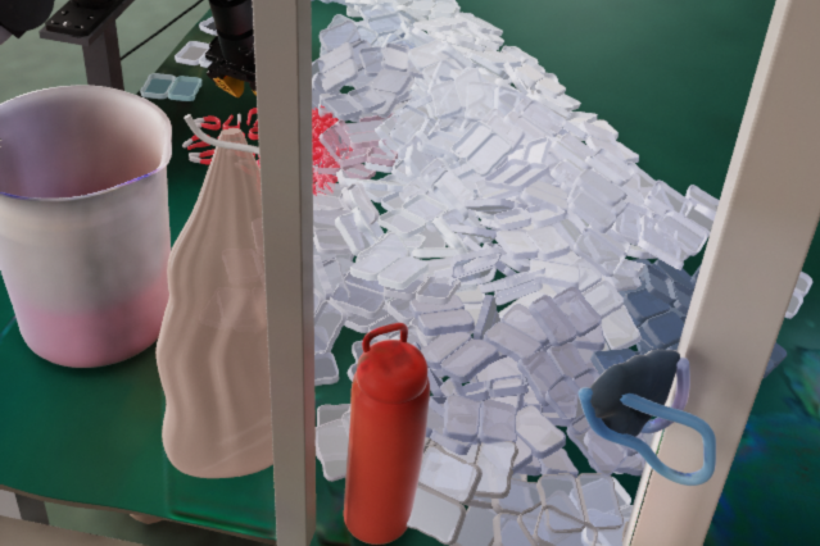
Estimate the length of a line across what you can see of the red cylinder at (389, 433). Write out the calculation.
True size ≈ 6.7 cm
Endpoints: (349, 431), (425, 436)
Apparent size = √((425 - 349)² + (436 - 431)²) = 76 px
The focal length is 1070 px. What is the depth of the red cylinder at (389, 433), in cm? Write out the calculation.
Depth = focal length × true size / apparent size = 1070 × 6.7 / 76 = 94.3 cm
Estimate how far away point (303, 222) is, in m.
0.762
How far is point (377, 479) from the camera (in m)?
0.939
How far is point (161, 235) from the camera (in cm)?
110.0
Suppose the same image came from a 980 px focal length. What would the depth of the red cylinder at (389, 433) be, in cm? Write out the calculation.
Depth = focal length × true size / apparent size = 980 × 6.7 / 76 = 86.4 cm
